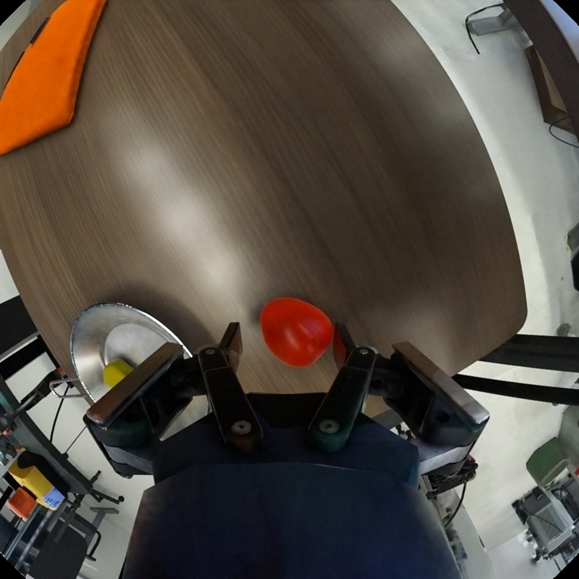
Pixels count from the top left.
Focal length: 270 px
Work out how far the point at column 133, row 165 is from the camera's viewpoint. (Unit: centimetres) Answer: 15.8
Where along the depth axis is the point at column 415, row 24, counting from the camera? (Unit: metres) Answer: 0.594
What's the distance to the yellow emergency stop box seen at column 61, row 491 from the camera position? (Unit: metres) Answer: 0.217
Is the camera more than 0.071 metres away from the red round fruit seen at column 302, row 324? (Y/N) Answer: Y
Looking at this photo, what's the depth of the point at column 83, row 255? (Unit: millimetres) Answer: 178
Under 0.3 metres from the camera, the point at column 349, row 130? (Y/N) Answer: Y
